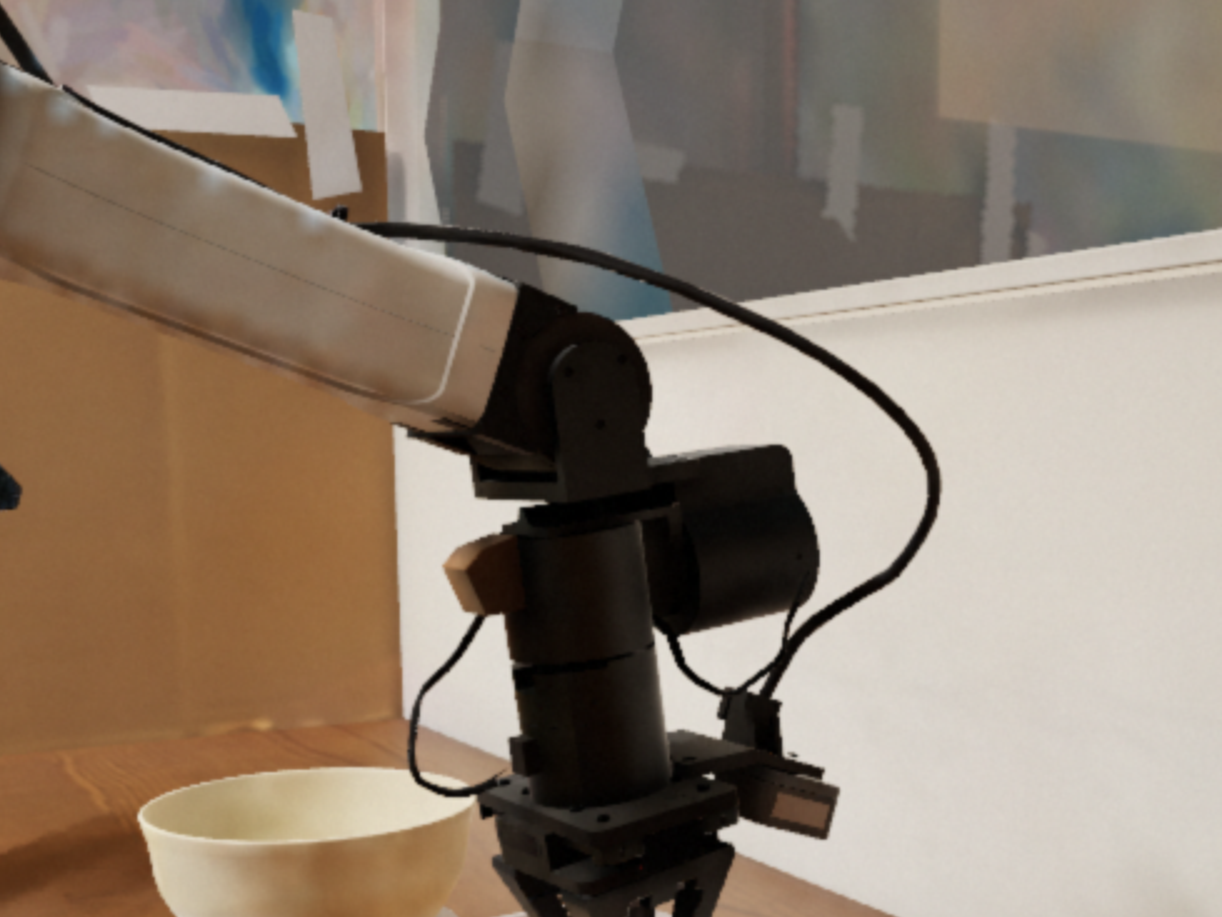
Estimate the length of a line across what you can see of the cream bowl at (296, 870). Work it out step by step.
True span: about 14.9 cm
Opposite edges: (155, 875), (466, 853)
Apparent span = sqrt((466 - 155)^2 + (875 - 853)^2) = 312 px
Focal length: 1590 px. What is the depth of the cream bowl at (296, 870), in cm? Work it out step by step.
Distance from the camera = focal length * true span / apparent span = 1590 * 14.9 / 312 = 75.9 cm
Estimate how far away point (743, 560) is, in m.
0.623
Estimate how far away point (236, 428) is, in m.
1.565
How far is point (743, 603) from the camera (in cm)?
63.2
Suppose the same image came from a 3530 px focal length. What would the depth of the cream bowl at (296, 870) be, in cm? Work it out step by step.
Distance from the camera = focal length * true span / apparent span = 3530 * 14.9 / 312 = 168.6 cm
